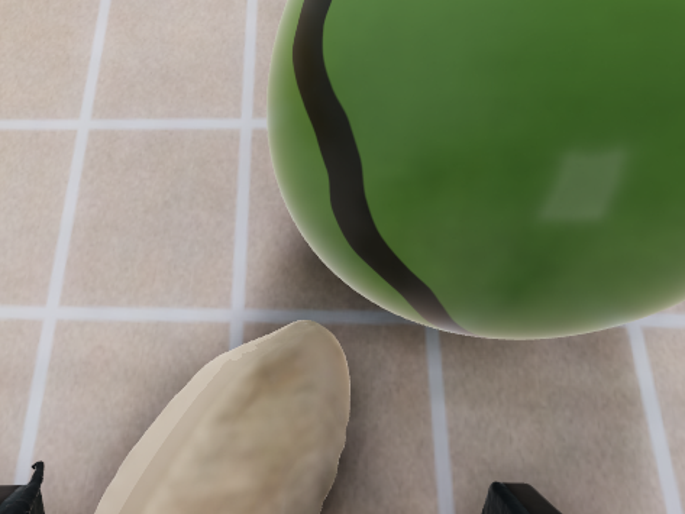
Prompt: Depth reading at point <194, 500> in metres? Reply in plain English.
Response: About 0.074m from the camera.

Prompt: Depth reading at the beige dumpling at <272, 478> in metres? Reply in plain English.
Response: About 0.084m from the camera.

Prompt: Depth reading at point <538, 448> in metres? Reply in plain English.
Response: About 0.105m from the camera.

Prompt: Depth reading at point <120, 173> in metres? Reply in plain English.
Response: About 0.121m from the camera.

